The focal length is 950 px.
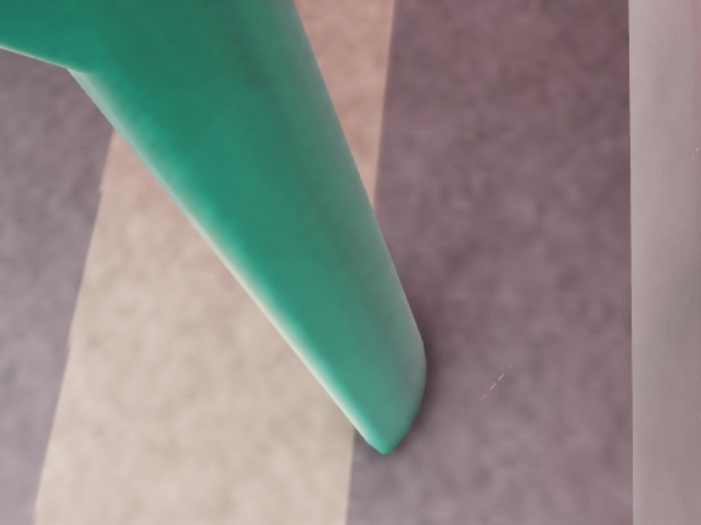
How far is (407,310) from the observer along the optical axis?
1.253 ft

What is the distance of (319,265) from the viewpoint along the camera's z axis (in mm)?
254

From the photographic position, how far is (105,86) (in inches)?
6.00

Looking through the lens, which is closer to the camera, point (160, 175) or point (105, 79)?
point (105, 79)

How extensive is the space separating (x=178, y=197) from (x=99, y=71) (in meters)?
0.047

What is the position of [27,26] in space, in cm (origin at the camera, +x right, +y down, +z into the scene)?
(-4.5, -3.3, 13.2)

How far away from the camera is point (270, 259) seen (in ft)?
0.748

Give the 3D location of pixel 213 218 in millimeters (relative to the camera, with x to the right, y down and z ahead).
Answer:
(-29, -9, 199)

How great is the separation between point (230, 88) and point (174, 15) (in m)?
0.026

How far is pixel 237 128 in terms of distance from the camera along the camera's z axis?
0.613 ft

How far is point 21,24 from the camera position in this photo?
0.131 meters

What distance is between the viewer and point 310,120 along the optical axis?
0.222 meters

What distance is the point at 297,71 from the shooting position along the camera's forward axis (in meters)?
0.209

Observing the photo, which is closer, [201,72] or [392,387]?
[201,72]

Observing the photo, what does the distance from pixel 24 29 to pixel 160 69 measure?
0.030 meters

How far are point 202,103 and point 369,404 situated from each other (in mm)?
204

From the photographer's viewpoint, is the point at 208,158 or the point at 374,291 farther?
the point at 374,291
